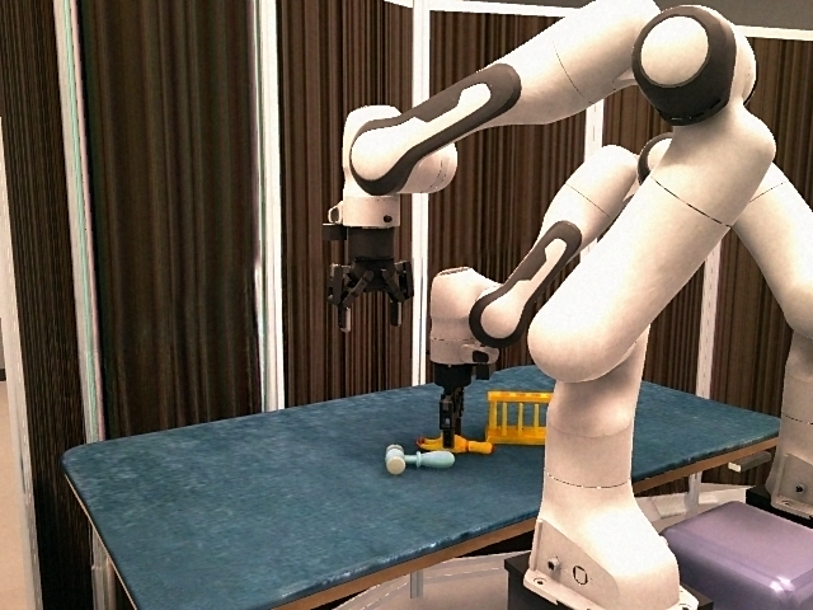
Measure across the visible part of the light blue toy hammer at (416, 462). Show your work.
True size ≈ 12.0 cm
Edge pixels: (384, 458), (449, 467)
Apparent size = √((449 − 384)² + (467 − 458)²) = 66 px
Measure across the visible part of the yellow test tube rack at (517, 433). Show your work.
True size ≈ 10.3 cm
Edge pixels: (517, 443), (519, 392)
Apparent size = √((519 − 517)² + (443 − 392)²) = 51 px
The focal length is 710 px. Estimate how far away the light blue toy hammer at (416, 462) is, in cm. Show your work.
Distance from the camera = focal length × true size ÷ apparent size = 710 × 12.0 ÷ 66 = 129.1 cm
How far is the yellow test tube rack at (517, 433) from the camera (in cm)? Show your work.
Distance from the camera = focal length × true size ÷ apparent size = 710 × 10.3 ÷ 51 = 143.4 cm
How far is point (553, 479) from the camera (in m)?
0.918
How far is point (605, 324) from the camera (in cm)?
79.9
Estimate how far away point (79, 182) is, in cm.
173.3
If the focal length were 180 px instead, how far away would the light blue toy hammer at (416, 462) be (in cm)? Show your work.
Distance from the camera = focal length × true size ÷ apparent size = 180 × 12.0 ÷ 66 = 32.7 cm
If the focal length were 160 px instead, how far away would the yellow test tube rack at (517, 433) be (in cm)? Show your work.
Distance from the camera = focal length × true size ÷ apparent size = 160 × 10.3 ÷ 51 = 32.3 cm
